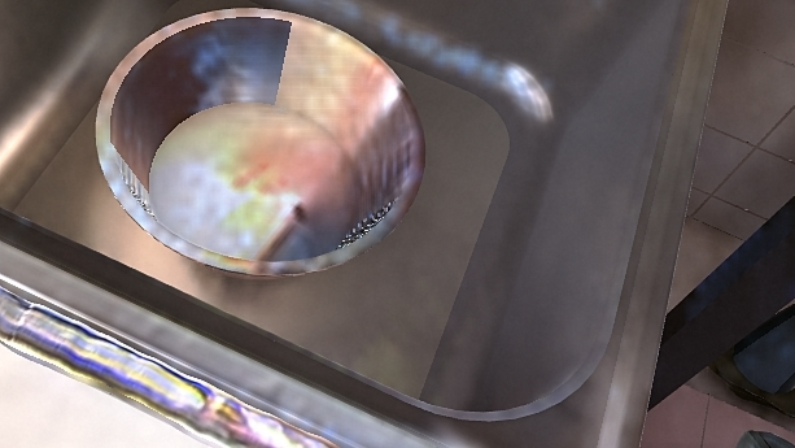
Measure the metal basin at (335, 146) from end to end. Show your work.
Physical span: about 19.4 cm
Opposite edges: (96, 144), (425, 144)
Span in the image = 425 - 96 = 329 px
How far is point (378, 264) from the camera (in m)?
0.56
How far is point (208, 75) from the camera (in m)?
0.60
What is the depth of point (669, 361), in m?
0.84
